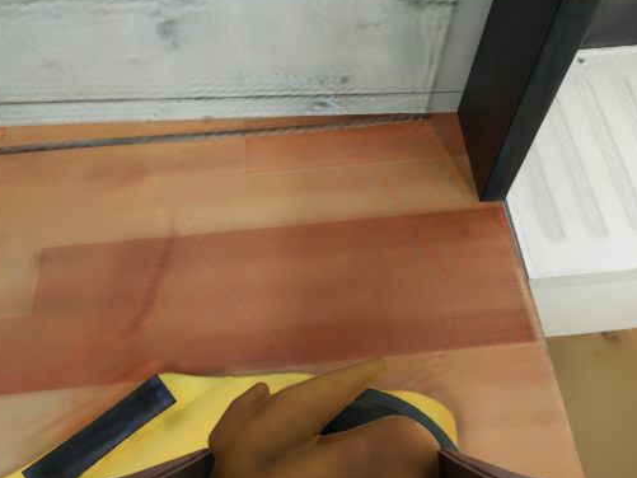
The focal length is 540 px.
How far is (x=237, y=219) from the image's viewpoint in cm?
23.7

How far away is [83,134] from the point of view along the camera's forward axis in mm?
259

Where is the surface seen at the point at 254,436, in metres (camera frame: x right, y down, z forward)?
(-0.014, 0.042, 0.116)

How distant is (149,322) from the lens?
0.711 ft

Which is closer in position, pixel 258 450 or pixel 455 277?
pixel 258 450

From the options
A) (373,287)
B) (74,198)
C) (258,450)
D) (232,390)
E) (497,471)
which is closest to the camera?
(497,471)

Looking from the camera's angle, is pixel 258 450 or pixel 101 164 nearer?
pixel 258 450

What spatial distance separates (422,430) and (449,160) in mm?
154

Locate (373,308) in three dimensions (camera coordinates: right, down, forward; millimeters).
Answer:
(22, 28, 217)

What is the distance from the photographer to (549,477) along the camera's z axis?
0.188 meters

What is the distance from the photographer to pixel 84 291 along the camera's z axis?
0.223m

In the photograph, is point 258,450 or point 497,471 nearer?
point 497,471

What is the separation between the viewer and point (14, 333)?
0.216 metres

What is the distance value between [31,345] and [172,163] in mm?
96

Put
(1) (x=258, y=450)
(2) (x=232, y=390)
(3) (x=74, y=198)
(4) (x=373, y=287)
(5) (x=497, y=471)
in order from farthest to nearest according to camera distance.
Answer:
(3) (x=74, y=198), (4) (x=373, y=287), (2) (x=232, y=390), (1) (x=258, y=450), (5) (x=497, y=471)

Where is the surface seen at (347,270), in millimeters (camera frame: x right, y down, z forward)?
(12, 13, 225)

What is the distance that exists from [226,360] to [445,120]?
0.151m

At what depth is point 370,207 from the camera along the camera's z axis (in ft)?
0.781

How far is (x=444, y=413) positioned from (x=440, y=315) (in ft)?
0.127

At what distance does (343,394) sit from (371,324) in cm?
9.5

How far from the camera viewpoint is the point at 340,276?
22.4 cm

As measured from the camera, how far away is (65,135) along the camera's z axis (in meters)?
0.259

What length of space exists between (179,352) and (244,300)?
0.032 m
